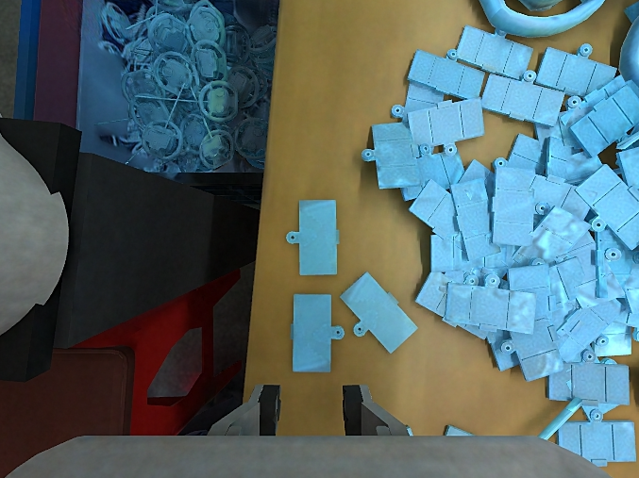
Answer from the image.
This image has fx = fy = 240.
- Robot, how far forward along the approach axis is point 607,397 from your fingertips?
- 19 mm
- Point 116,218 — left of the gripper or not? (Y/N)
- Y
- Is the target, point 333,267, left or right of where the fingers are?
- Right
